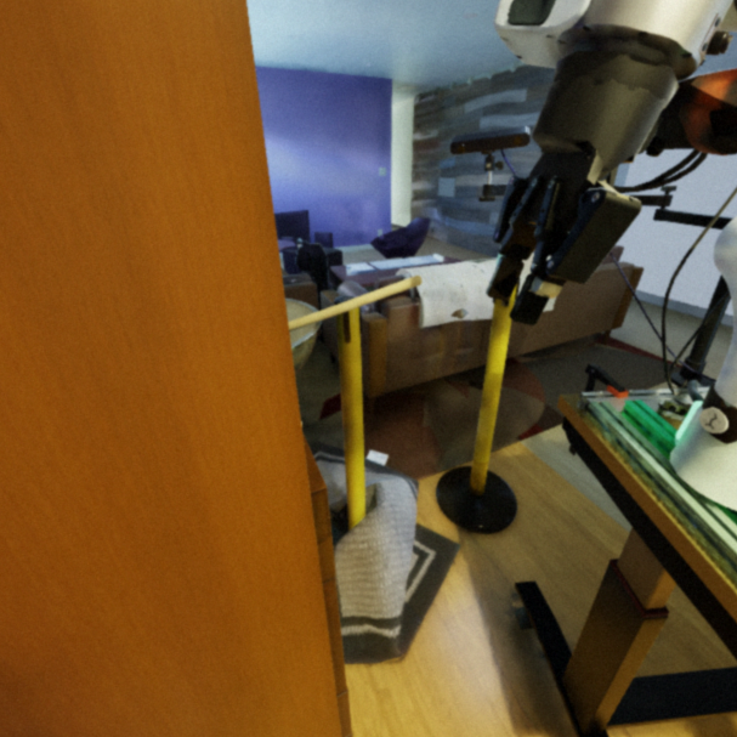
<question>Which is further into the scene, the surface at <24, 550> or the barrier post located at <465, 489>?</question>
<answer>barrier post located at <465, 489></answer>
<question>camera distance: the surface at <169, 697> less than the surface at <23, 509>? Reply YES or NO.</question>
<answer>NO.</answer>
<question>The surface at <313, 318> is how far from the camera (millimetres)? Number only.</question>
<answer>415</answer>
<question>What is the depth value of the surface at <193, 346> (millimetres)? Number only.</question>
<answer>221</answer>
<question>I'm trying to tell which is farther from the camera, the surface at <251, 207> or the surface at <415, 662>.</question>
<answer>surface at <415, 662></answer>
